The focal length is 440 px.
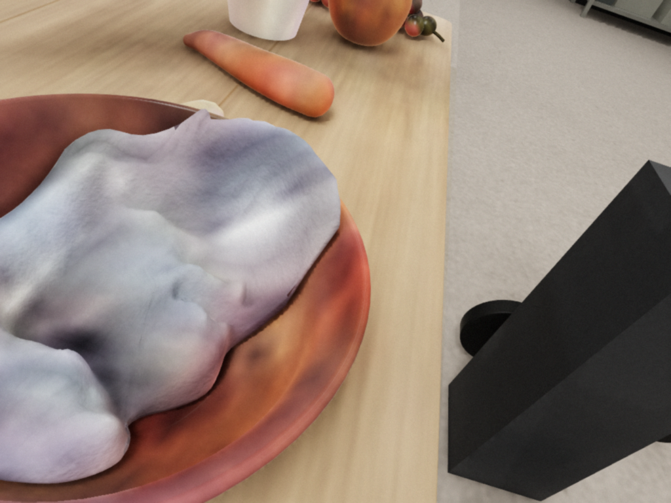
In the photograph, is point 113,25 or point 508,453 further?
point 508,453

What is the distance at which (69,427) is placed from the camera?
113 millimetres

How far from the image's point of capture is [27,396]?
0.118 meters

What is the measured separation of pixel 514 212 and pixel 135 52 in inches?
40.37

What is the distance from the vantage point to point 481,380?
615 millimetres

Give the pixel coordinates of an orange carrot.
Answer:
(272, 82)

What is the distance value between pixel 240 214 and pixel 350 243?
0.171 feet

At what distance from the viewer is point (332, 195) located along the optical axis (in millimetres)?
141

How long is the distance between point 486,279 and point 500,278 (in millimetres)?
38

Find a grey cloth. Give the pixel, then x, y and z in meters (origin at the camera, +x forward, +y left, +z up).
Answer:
(154, 245), at (0.163, 0.066, 0.002)

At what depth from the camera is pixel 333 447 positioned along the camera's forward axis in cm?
15.7

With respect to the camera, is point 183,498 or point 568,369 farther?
point 568,369

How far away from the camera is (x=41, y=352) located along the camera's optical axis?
128mm

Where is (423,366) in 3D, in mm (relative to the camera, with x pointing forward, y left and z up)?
(190, -38, -49)

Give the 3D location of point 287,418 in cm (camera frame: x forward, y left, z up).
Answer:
(10.1, 1.1, -3.8)

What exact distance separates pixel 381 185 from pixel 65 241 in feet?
0.575

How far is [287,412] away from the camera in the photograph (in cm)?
10.4

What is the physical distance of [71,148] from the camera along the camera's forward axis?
159 mm

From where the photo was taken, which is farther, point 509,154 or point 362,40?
point 509,154
